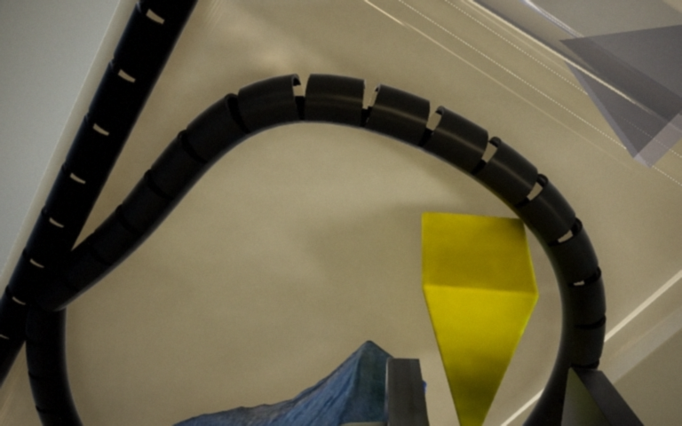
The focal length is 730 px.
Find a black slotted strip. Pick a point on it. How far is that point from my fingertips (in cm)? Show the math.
Where the fingertips would meet: pixel (486, 403), depth ≈ 16.4 cm
Black slotted strip: pixel (83, 157), depth ≈ 16.5 cm
Ahead = object depth - fingertip depth = 16.5 - 16.4 = 0.1 cm
Right of the fingertips ≈ -9.1 cm
Down from the fingertips ≈ -5.6 cm
Distance = √(ahead² + right² + down²) = √(0.1² + (-9.1)² + (-5.6)²) = 10.7 cm
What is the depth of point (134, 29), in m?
0.148
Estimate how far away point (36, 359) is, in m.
0.204
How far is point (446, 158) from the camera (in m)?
0.157
